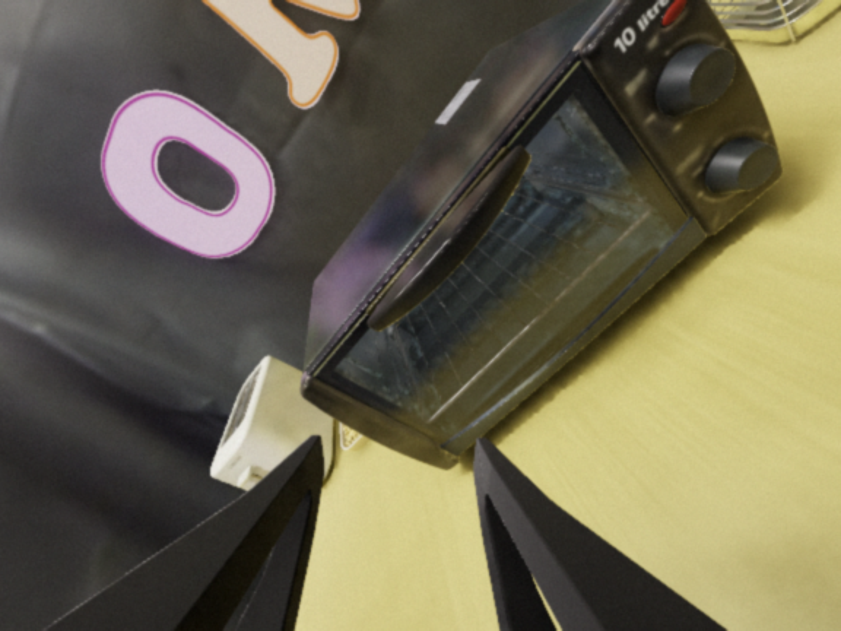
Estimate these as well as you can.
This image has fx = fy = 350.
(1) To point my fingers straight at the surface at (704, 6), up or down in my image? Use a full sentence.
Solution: For pointing at the surface at (704, 6), the required shift in the wrist image is up.
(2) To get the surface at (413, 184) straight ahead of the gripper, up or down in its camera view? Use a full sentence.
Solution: To be aimed dead at the surface at (413, 184), I should move in my camera view up.
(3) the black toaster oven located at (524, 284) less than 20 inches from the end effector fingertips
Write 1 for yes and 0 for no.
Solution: 1
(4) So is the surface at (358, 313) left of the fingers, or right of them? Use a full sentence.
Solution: From the hand's current position, the surface at (358, 313) is to the left.
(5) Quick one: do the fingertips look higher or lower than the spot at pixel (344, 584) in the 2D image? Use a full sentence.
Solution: The fingertips are higher in the 2D image.
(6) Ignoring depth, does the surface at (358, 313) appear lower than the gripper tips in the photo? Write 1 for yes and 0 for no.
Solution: 0.
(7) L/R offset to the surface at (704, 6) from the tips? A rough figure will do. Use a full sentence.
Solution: Measured sideways from the fingers, the position of the surface at (704, 6) is 7 inches right.
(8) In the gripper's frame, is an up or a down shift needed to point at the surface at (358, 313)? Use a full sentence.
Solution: For pointing at the surface at (358, 313), the required vertical shift in the tool frame is down.
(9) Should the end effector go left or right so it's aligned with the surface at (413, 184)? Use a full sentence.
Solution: To center on the surface at (413, 184), the arm must translate right.
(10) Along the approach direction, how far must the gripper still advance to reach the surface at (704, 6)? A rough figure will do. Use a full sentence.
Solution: Along where the gripper points, the separation between its tips and the surface at (704, 6) is 7 inches.
